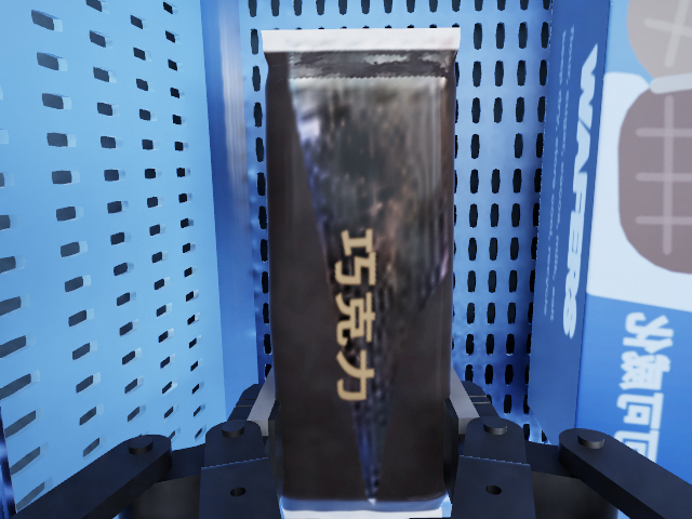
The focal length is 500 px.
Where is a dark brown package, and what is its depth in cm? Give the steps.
Location: (349, 460)
Opposite edges: (268, 273), (453, 273)
Apparent size = 453 − 268 = 185 px
True size ≈ 4.5 cm
Distance from the camera = focal length × true size / apparent size = 500 × 4.5 / 185 = 12.2 cm
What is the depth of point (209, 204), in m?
0.17
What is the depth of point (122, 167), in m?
0.12
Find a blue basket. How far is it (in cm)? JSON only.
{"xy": [217, 109], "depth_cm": 16.9}
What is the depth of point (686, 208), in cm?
12.7
